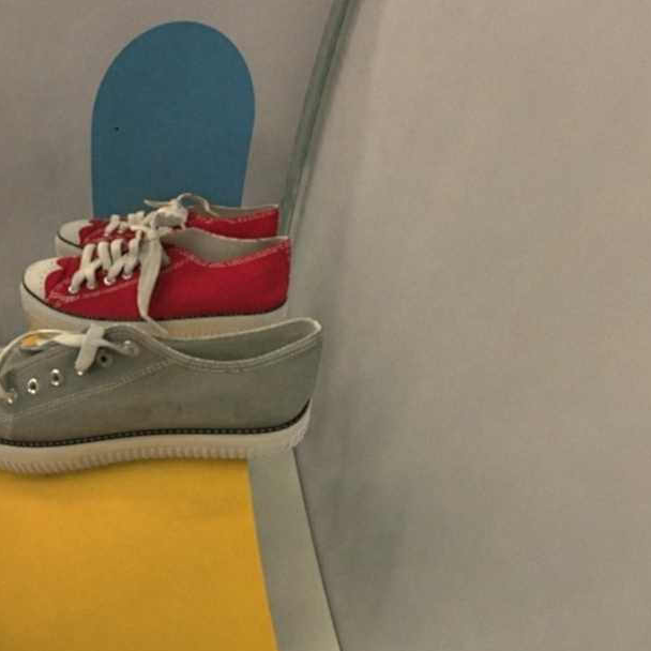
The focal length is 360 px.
What is the Euclidean distance between the grey shoe near x=156, y=409 and the spot at pixel x=438, y=318 in mm? Use a full sentence. -> In the real scene, the grey shoe near x=156, y=409 and the spot at pixel x=438, y=318 are separated by 169 mm, point to point.
Compute the depth of the spot at pixel x=303, y=473 in camera coordinates. (in mm) Use a full sentence. -> The distance between the lens and the spot at pixel x=303, y=473 is 492 mm.
Tell me the distance from the viewpoint to the grey shoe near x=156, y=409. (in mm) Use a full sentence. -> The distance from the camera to the grey shoe near x=156, y=409 is 166 mm.
Where along the depth axis is the spot at pixel x=438, y=318, counting from the camera in mm? Use a full sentence. -> The spot at pixel x=438, y=318 sits 209 mm from the camera.
How far back from the lens is the spot at pixel x=495, y=328 in mm? Use a full sentence. -> The distance from the camera to the spot at pixel x=495, y=328 is 162 mm.
Is the camera more than 300 mm away from the spot at pixel x=26, y=185? Reply YES or NO. -> YES.
Tell me how far into the scene the spot at pixel x=285, y=486 sits, measured from the camera. (in mm) Use a full sentence. -> In camera coordinates, the spot at pixel x=285, y=486 has a depth of 478 mm.
Is the camera closer to the spot at pixel x=16, y=127 than to the spot at pixel x=626, y=443? Reply YES or NO. -> NO.
